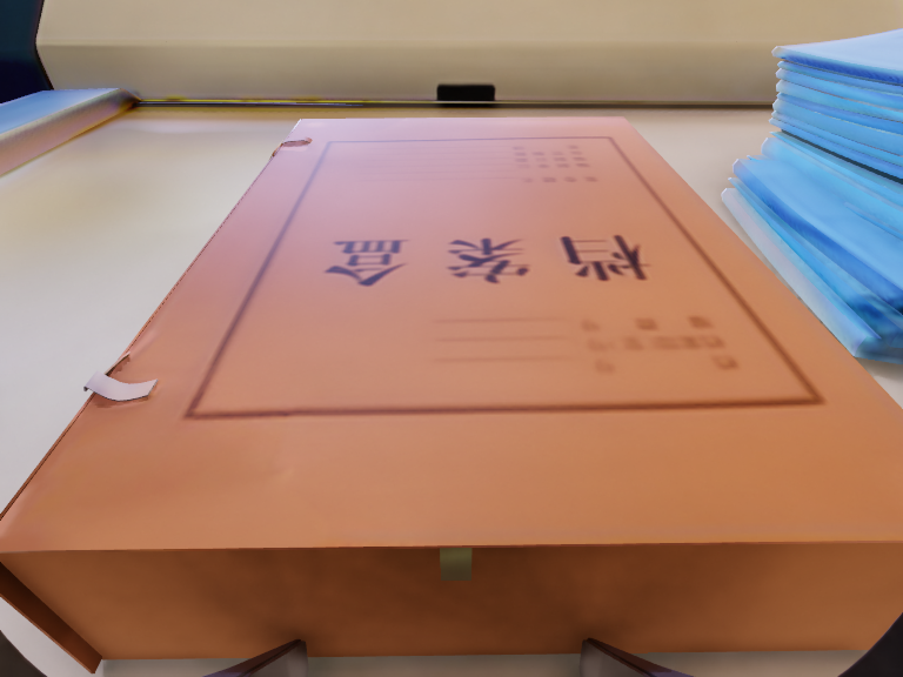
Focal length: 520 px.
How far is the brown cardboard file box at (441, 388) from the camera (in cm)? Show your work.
Actual size ~ 21.5 cm
Endpoints: (88, 399), (871, 375)
Size in pixels = sqrt((871 - 88)**2 + (399 - 375)**2) = 783 px
Distance = focal length * actual size / size in pixels = 520 * 21.5 / 783 = 14.3 cm
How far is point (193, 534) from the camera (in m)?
0.109
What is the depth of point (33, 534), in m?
0.109
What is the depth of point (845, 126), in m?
0.330
